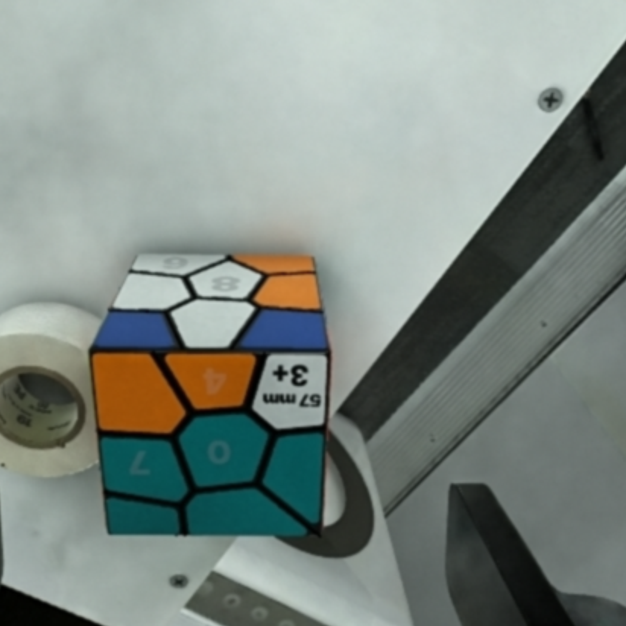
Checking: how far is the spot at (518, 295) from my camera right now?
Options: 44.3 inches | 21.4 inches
44.3 inches
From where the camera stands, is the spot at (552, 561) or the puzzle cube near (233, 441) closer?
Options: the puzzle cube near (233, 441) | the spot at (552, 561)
the puzzle cube near (233, 441)
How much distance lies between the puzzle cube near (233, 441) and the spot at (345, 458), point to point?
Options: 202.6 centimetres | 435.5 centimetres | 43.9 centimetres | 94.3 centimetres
94.3 centimetres
